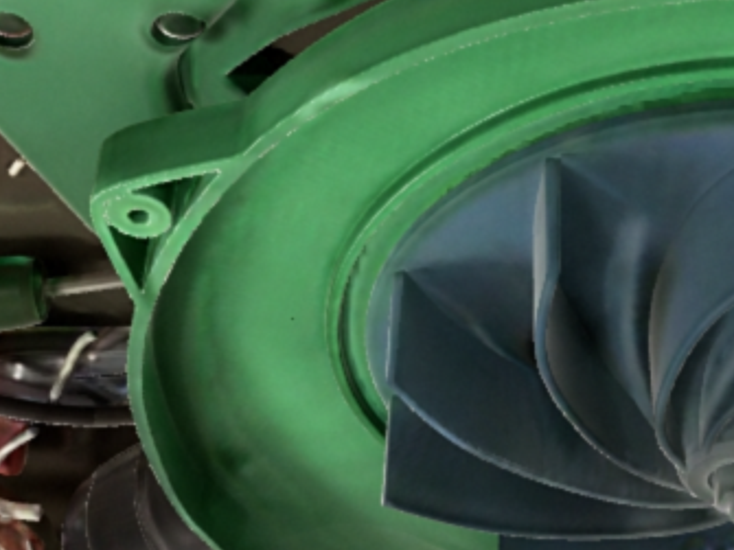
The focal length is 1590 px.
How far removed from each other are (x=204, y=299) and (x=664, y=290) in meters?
0.070

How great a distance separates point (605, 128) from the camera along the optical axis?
0.209m

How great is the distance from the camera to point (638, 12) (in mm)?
194

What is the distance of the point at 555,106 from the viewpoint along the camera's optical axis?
208 millimetres

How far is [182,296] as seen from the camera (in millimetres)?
243

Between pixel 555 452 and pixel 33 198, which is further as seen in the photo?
pixel 33 198

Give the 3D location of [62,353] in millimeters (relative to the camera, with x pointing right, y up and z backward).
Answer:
(-87, -22, -448)

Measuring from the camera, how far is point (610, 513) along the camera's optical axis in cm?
25.5

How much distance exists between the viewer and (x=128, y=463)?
0.475 metres

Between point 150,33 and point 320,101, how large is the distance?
0.075 metres

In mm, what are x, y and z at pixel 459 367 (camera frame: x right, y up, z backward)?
(14, -14, -241)

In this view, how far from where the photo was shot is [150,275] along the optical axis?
8.61 inches

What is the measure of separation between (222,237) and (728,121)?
74 mm

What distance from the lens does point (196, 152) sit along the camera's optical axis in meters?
0.201

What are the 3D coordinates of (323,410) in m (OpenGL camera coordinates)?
(-0.008, -0.023, -0.273)

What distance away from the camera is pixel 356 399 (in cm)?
26.7

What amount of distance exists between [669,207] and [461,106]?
33mm

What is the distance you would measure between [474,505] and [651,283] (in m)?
0.050

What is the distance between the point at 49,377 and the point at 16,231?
2.08 inches
